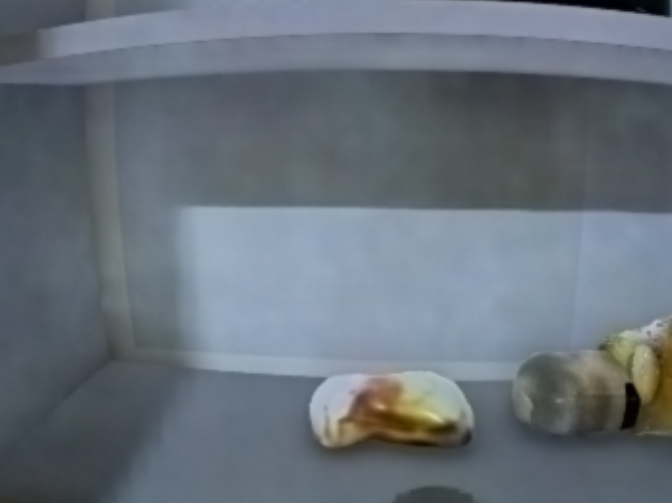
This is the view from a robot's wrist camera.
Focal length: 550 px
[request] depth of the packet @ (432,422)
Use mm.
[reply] 404mm
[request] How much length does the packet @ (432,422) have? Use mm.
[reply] 128mm
